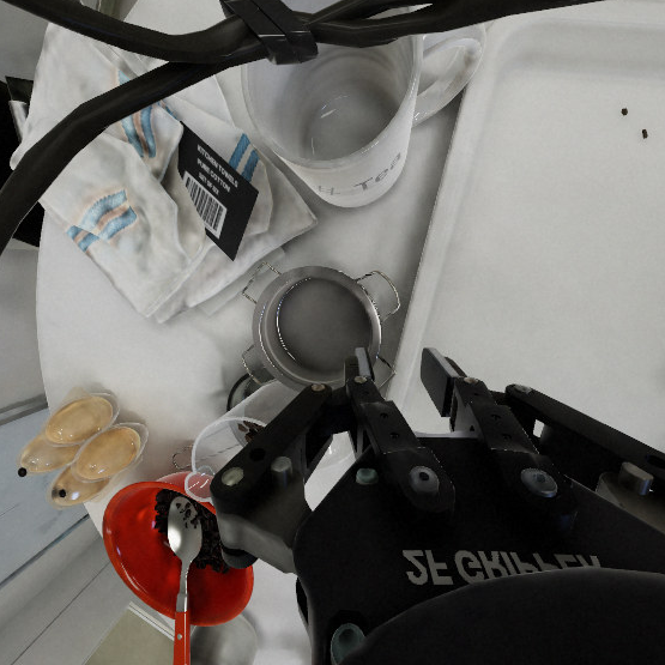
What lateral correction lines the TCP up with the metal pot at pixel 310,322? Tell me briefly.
Should be 2.2 in left.
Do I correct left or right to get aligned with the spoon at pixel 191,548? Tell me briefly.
From what I can see, left.
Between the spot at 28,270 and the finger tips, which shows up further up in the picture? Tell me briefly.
The spot at 28,270 is further up in the picture.
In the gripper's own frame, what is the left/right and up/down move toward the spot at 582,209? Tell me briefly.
Go 5.1 in right and 3.6 in up.
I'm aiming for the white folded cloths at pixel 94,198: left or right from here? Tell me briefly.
The answer is left.
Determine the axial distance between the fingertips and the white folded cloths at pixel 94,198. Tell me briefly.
About 2.2 in along the axis.
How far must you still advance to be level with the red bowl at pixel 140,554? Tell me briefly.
Around 2.0 in to go.
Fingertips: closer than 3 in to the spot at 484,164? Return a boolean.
False
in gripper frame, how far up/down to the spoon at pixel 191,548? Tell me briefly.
The gripper should go 9.7 in down.
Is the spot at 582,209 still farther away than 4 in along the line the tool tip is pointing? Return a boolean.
False
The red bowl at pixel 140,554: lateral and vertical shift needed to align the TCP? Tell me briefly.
9.6 in left and 10.1 in down, roughly.
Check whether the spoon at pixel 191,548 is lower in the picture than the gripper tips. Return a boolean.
True.
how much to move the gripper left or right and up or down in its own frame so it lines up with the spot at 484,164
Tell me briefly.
Move 2.6 in right and 4.7 in up.
